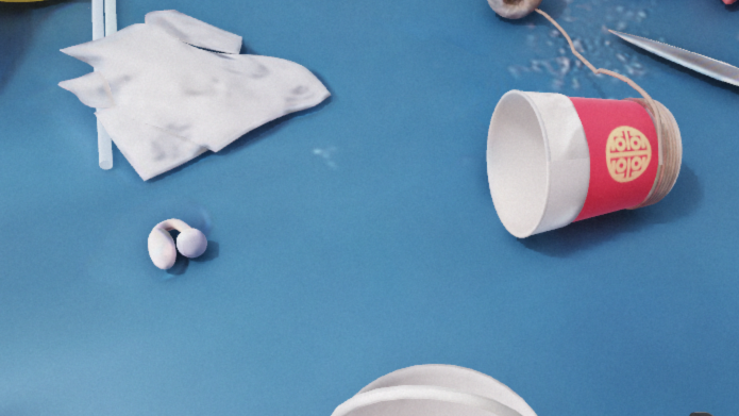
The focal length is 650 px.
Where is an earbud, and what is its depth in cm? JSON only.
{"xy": [188, 248], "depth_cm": 33.3}
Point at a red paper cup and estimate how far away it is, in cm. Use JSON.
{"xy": [588, 170], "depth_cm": 30.8}
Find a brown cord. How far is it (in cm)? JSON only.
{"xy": [658, 120], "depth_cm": 30.9}
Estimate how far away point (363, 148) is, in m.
0.392
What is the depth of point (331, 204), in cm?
36.6
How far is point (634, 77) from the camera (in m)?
0.430
